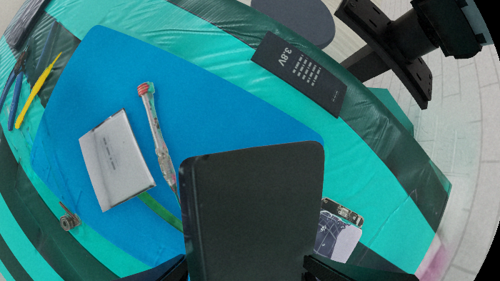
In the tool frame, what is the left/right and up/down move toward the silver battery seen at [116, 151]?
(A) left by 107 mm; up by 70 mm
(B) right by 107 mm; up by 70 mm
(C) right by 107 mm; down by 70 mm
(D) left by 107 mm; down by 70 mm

(A) left by 107 mm; up by 70 mm

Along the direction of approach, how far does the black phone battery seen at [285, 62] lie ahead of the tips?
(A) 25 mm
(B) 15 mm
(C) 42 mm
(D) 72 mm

(D) 72 mm

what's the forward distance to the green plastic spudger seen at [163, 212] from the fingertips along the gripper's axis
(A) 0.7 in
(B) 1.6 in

(B) 1.6 in

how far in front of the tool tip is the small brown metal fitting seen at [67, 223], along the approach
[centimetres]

2.2 cm.

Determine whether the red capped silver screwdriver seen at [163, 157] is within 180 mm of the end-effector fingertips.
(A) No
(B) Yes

(B) Yes

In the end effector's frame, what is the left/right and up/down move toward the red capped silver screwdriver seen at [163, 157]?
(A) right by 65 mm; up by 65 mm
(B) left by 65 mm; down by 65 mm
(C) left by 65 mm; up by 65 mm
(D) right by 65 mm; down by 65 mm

(C) left by 65 mm; up by 65 mm

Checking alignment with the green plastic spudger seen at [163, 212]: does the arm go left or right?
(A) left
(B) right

(A) left

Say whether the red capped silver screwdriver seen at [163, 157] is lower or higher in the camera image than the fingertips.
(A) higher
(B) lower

(A) higher

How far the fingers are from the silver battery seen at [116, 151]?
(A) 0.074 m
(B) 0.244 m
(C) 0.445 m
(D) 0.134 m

(D) 0.134 m

